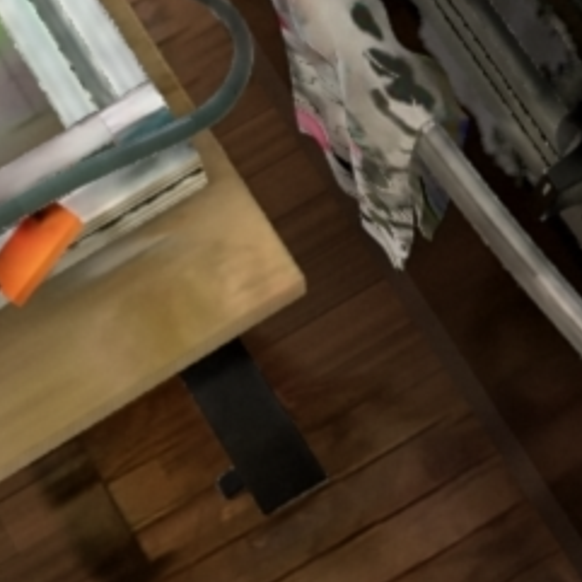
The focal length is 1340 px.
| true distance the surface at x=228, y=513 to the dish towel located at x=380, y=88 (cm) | 80.3 |
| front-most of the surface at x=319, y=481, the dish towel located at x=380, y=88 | dish towel located at x=380, y=88 |
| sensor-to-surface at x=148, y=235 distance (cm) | 55.9 |
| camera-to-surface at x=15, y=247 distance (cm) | 50.7 |
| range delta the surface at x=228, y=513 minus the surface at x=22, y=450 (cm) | 83.2 |
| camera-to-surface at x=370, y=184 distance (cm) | 76.8 |
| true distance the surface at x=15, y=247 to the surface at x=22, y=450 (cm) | 8.8 |
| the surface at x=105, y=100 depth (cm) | 54.5 |
